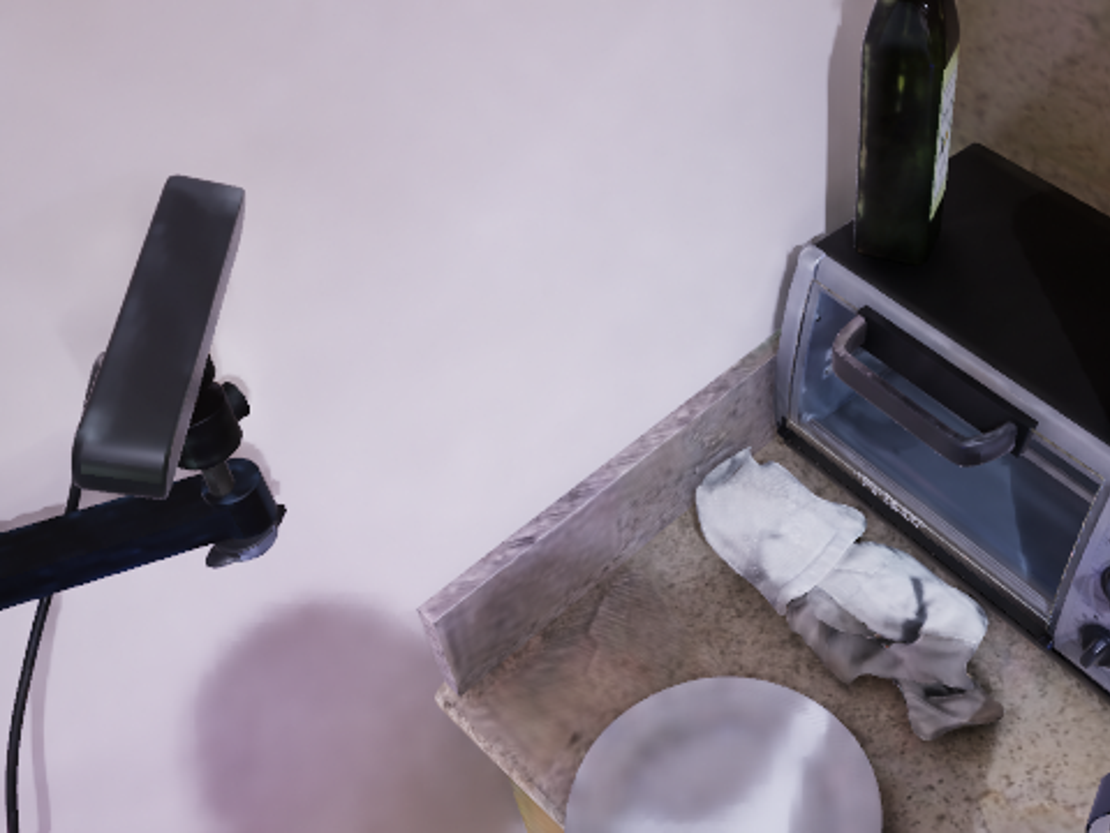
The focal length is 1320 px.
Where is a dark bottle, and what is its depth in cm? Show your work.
Position in the image: (893, 211)
Edges: (858, 130), (950, 133)
Apparent span = √((950 − 858)² + (133 − 130)²) = 92 px
Real span ≈ 6.5 cm
Depth = focal length × real span ÷ apparent span = 1320 × 6.5 ÷ 92 = 93.3 cm
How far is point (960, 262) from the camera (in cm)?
100.4
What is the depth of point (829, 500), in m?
1.121
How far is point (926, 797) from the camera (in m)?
0.937
